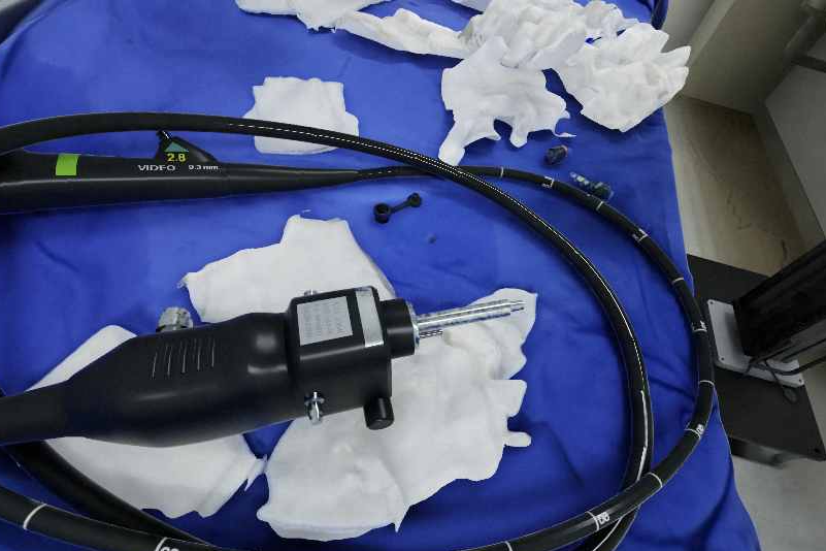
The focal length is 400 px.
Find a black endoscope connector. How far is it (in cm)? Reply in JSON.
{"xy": [175, 382], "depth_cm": 17.5}
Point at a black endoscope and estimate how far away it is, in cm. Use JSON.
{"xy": [21, 179], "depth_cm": 24.6}
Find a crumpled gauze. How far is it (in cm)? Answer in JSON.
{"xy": [529, 104], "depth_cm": 42.1}
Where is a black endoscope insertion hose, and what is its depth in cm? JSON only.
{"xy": [45, 520], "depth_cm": 15.8}
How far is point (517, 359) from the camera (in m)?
0.282
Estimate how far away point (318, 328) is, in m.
0.183
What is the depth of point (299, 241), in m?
0.301
